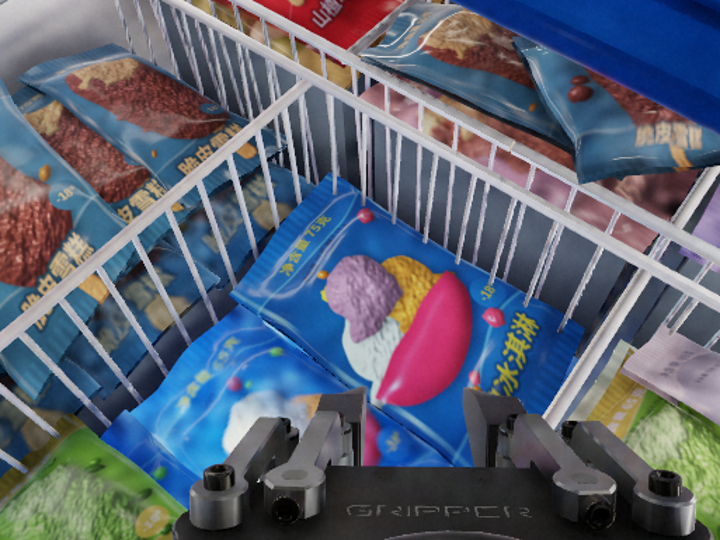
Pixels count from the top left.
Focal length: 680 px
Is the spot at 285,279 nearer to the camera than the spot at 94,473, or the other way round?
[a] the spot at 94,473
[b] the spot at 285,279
a
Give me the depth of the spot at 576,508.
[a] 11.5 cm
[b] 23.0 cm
a
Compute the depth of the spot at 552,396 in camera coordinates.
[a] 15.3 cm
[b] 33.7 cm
b
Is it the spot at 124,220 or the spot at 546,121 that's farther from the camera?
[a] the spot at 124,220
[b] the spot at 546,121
a
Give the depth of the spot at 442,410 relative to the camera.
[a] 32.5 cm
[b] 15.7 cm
a
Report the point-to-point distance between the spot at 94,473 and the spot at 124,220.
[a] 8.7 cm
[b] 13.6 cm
b
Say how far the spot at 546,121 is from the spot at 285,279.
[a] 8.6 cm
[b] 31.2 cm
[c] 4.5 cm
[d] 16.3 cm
d
